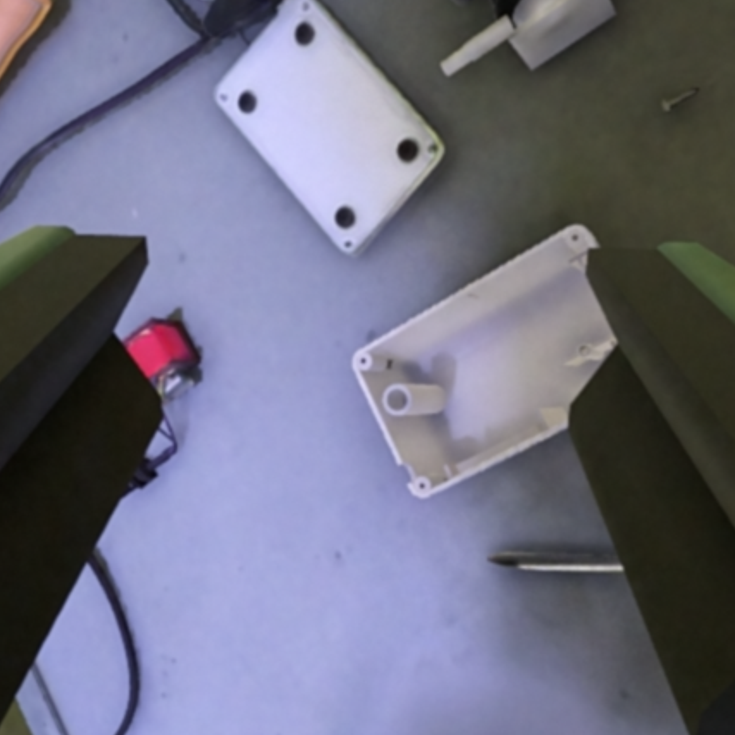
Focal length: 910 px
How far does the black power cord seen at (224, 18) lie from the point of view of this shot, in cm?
Approximately 37.5 centimetres
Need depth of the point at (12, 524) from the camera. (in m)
Approximately 0.070 metres
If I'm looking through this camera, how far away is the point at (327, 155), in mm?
Approximately 365 millimetres
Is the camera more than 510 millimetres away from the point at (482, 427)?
No
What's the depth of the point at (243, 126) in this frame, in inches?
Approximately 15.0 inches
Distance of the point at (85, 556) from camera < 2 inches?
No
